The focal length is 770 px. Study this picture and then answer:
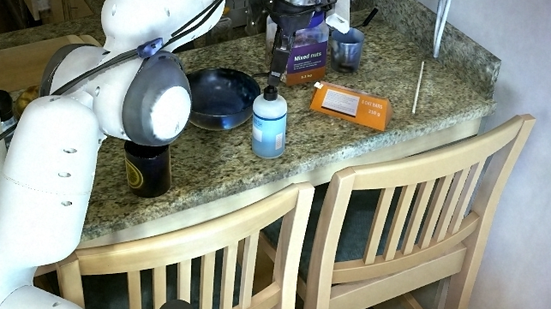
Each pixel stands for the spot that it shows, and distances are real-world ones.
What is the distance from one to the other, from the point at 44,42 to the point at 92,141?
1195mm

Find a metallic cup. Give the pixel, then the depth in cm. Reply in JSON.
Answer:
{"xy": [344, 61], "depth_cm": 178.1}

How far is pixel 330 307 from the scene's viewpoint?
1.74 m

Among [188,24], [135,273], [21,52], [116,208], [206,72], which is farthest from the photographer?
[21,52]

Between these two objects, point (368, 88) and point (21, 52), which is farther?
point (21, 52)

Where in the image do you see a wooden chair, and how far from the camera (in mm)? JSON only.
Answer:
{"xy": [391, 246], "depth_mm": 1634}

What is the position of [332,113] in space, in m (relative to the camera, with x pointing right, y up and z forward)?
(0.123, 0.090, 1.673)

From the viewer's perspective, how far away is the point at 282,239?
1.51 m

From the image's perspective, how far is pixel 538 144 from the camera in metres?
1.66

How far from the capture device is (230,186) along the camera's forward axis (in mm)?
1486

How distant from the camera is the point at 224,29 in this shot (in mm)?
1991

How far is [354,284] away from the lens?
5.786 ft

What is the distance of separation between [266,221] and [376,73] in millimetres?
604

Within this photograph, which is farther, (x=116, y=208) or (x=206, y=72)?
(x=206, y=72)

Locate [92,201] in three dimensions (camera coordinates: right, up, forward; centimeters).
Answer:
(-34.4, -8.8, 142.8)

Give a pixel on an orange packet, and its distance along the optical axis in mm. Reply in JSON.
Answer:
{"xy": [341, 98], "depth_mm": 1668}

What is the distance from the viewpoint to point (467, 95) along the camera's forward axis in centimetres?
175.7

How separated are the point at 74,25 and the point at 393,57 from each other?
0.92 m

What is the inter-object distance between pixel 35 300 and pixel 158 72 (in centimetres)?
32.0

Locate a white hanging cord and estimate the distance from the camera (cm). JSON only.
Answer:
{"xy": [436, 35], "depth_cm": 181.8}

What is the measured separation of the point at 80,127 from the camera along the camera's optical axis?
2.977ft
